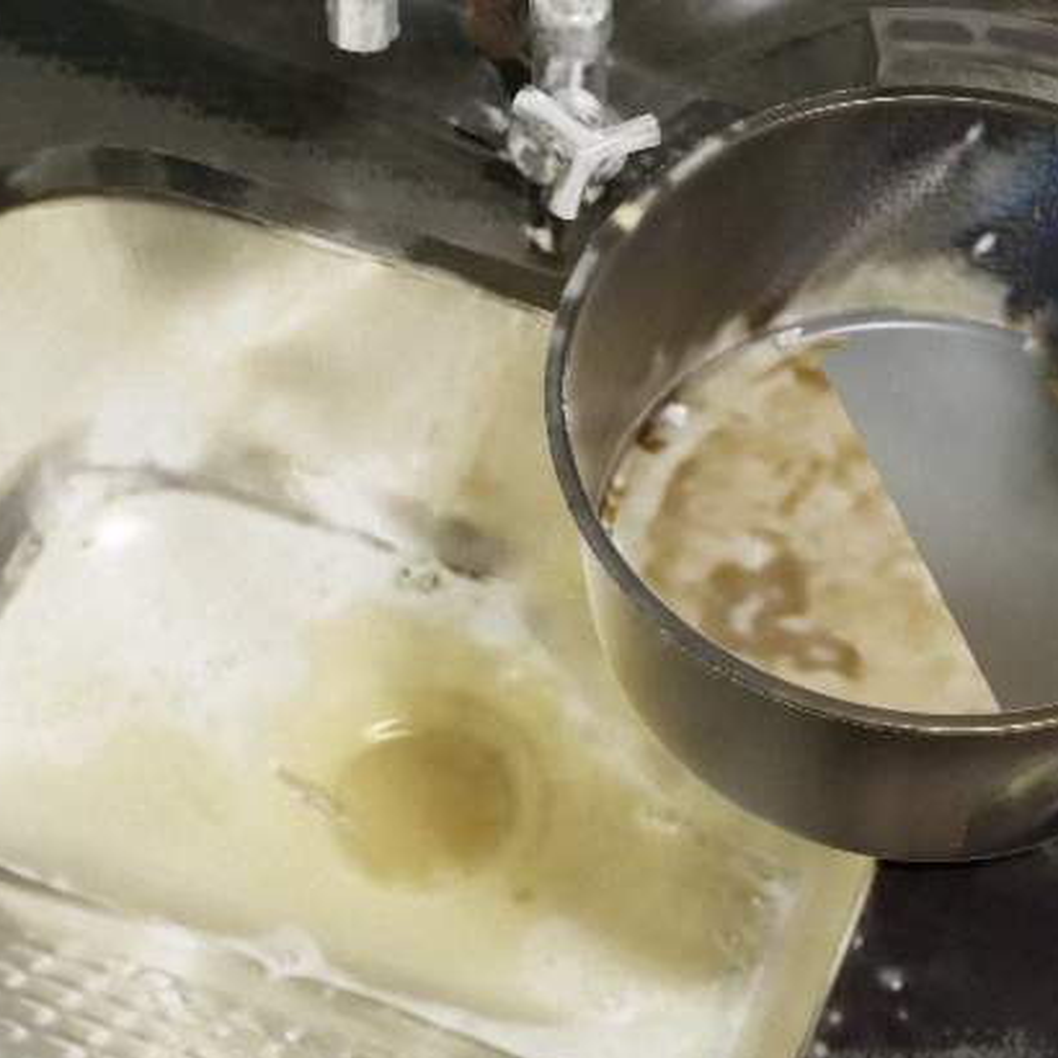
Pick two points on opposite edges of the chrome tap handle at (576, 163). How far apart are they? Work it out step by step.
True span ≈ 3.2 cm
Edges: (564, 218), (586, 121)
Apparent span = √((586 − 564)² + (218 − 121)²) = 99 px
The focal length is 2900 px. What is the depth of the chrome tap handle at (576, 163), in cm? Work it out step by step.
Depth = focal length × true span / apparent span = 2900 × 3.2 / 99 = 93.7 cm
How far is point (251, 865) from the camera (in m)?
1.074
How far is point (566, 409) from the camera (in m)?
0.808
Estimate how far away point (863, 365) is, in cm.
93.4
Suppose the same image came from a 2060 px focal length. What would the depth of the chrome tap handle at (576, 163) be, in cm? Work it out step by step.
Depth = focal length × true span / apparent span = 2060 × 3.2 / 99 = 66.6 cm
